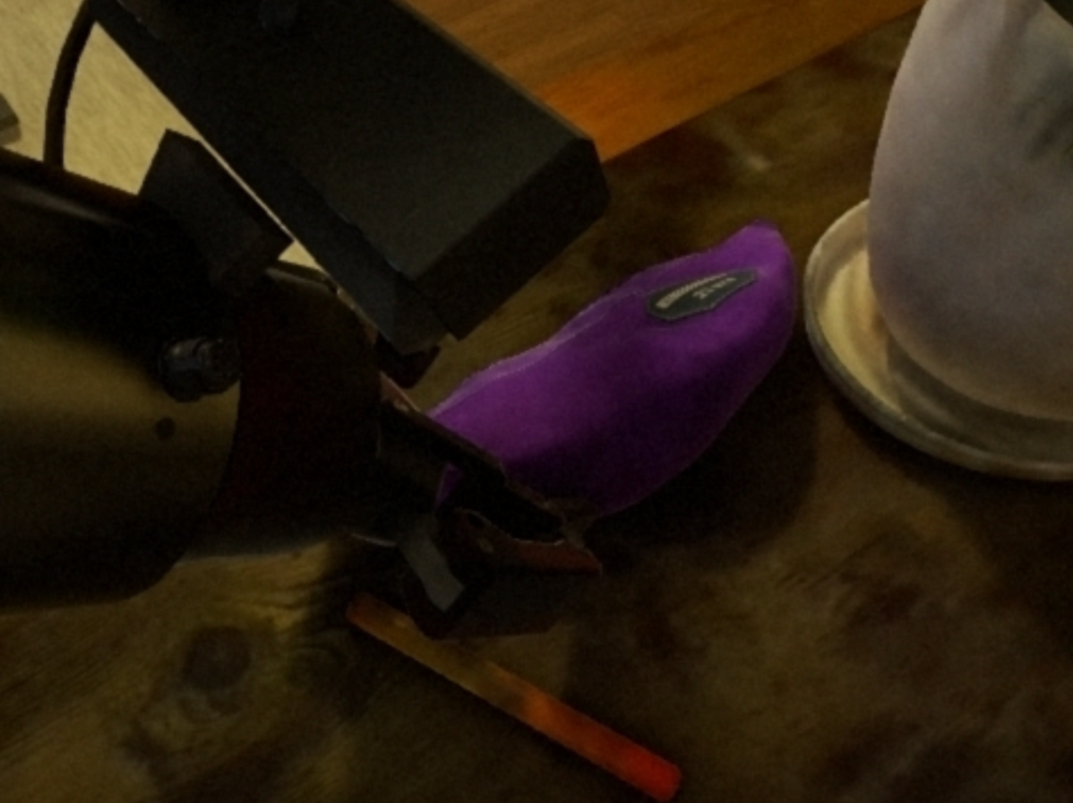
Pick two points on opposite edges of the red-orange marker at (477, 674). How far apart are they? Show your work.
True size ~ 12.6 cm
Edge pixels: (349, 601), (676, 788)
Apparent size = sqrt((676 - 349)**2 + (788 - 601)**2) = 377 px
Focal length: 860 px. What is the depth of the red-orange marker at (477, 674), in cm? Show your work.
Distance = focal length * true size / apparent size = 860 * 12.6 / 377 = 28.7 cm
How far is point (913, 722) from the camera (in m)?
0.292
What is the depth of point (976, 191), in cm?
25.8
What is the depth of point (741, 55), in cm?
171.1
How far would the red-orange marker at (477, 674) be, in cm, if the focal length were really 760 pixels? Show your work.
Distance = focal length * true size / apparent size = 760 * 12.6 / 377 = 25.4 cm
